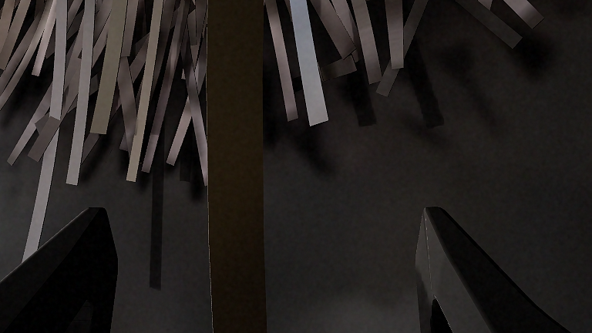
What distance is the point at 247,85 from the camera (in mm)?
138

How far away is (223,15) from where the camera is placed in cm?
13.4

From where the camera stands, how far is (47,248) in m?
0.098

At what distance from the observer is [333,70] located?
47.3 centimetres

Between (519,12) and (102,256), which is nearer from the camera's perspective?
(102,256)

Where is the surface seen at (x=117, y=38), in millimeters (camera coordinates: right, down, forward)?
(-123, -88, 484)

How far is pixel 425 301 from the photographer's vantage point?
11.2cm

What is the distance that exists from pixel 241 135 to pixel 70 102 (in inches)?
16.58

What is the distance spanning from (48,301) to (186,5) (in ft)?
1.455

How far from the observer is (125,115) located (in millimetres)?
513

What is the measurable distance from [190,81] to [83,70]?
80mm

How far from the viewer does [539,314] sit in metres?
0.081

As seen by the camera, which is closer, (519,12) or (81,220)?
(81,220)

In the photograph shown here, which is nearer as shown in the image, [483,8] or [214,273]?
[214,273]

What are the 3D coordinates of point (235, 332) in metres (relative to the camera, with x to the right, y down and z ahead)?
(-0.013, 0.035, 0.147)

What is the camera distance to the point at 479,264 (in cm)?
9.3

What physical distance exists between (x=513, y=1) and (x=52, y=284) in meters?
0.356

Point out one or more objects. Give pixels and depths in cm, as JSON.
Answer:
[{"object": "flat strips", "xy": [170, 62], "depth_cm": 51.1}, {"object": "bamboo strip", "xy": [241, 289], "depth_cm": 14.6}]
